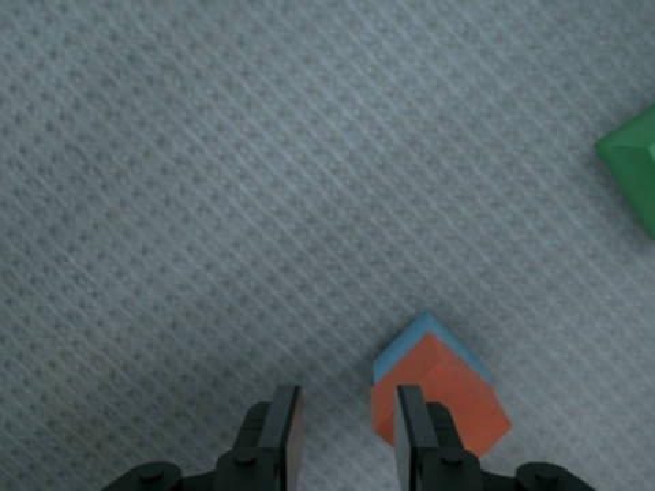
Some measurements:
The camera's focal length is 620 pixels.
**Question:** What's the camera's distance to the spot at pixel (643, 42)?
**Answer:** 25.3 centimetres

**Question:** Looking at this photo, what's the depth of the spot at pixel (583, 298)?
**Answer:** 27.5 centimetres

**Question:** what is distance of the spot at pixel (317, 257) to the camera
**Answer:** 27.7 centimetres

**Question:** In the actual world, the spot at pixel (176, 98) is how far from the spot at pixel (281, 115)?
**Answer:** 4.6 centimetres

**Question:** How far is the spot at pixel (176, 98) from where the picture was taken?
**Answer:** 26.7 centimetres

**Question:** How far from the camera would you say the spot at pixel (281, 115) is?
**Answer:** 26.6 centimetres

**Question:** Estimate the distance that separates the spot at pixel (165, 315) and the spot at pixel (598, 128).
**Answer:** 20.9 centimetres

